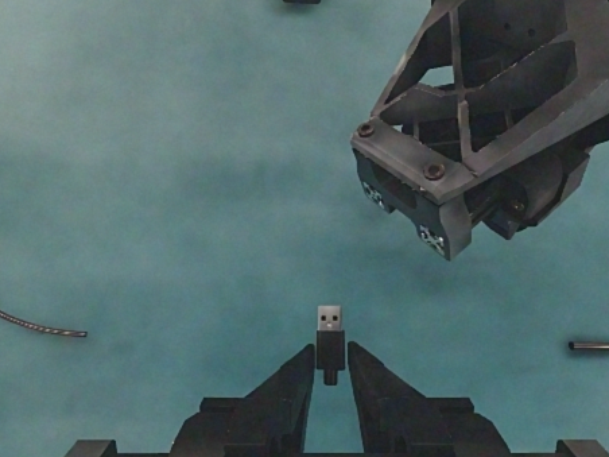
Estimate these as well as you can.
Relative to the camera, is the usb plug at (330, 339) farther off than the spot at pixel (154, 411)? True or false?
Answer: false
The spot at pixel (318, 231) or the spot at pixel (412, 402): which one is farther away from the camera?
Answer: the spot at pixel (318, 231)
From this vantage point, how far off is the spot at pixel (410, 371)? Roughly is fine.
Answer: 24 centimetres
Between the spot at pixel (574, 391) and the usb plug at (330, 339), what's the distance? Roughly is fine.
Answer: 17 centimetres
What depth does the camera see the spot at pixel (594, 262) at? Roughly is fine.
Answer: 25 centimetres
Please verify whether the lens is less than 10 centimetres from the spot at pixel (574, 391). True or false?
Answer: false
